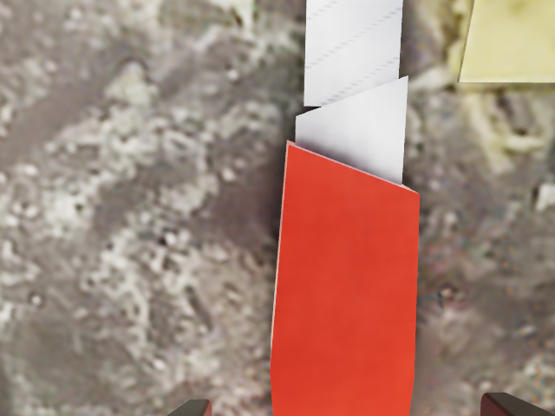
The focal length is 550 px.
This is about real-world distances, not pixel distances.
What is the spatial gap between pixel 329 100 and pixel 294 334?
0.046 metres

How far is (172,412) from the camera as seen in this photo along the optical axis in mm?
94

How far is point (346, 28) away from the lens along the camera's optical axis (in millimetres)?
103

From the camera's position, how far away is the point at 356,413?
0.107 metres

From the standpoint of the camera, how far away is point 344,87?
0.105 m

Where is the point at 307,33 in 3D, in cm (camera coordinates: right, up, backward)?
(0.6, 3.3, -10.3)

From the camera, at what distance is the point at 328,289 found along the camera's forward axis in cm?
10.3

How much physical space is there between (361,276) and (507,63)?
5.5cm

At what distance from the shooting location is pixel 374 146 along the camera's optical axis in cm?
10.6

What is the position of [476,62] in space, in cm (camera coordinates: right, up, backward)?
(4.1, 3.0, -11.3)

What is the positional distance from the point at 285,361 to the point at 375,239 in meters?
0.029

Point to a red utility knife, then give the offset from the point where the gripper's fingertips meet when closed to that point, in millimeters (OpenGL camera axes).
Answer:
(342, 211), offset (-1, 40, 3)

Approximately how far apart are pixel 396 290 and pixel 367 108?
0.115 ft

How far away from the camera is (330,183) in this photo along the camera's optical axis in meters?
0.100

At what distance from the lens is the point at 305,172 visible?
99 mm
